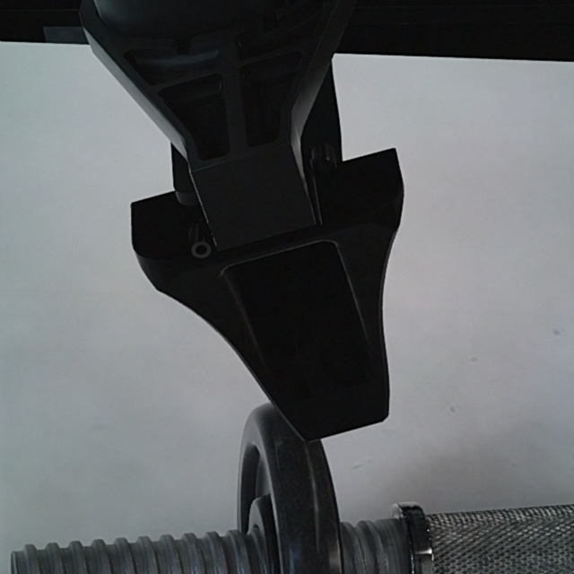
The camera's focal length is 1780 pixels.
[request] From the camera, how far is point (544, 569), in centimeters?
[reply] 50.3 centimeters
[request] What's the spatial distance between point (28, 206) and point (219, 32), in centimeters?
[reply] 31.1 centimeters
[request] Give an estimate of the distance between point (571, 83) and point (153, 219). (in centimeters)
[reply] 37.7 centimeters
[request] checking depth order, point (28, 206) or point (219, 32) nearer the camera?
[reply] point (219, 32)
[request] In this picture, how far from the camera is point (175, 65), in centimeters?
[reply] 37.5 centimeters
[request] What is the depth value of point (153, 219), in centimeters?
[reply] 36.3 centimeters
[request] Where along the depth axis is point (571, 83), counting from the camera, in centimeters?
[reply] 70.6 centimeters
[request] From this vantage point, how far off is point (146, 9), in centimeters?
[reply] 37.6 centimeters
